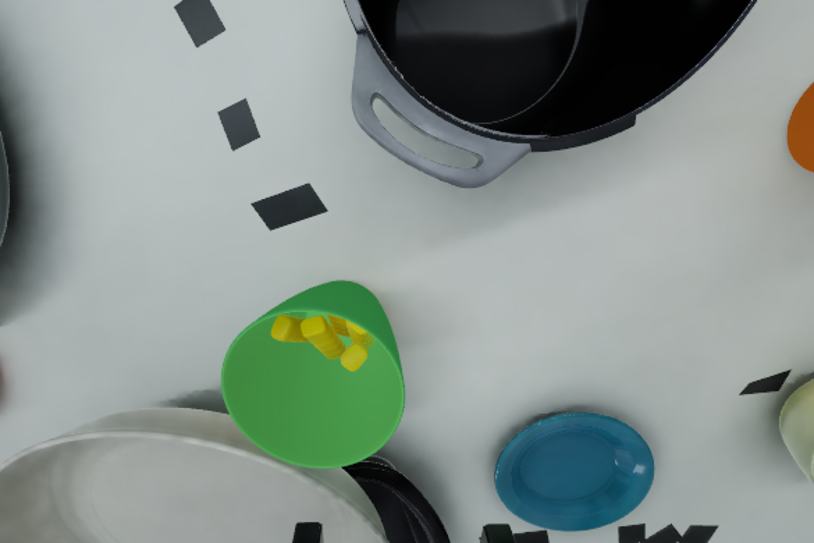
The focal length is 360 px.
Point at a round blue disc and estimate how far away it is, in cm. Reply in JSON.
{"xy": [580, 478], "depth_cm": 24.5}
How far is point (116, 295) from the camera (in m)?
0.233
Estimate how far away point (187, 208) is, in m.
0.210
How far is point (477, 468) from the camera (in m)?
0.254
